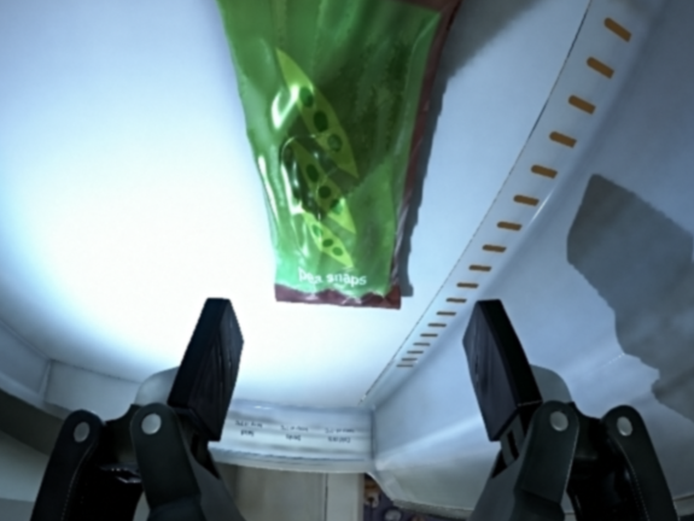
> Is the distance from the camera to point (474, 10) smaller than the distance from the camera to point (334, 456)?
yes
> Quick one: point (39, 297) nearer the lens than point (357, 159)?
no
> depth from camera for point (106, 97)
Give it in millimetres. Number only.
78
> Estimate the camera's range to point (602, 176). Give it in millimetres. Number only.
83
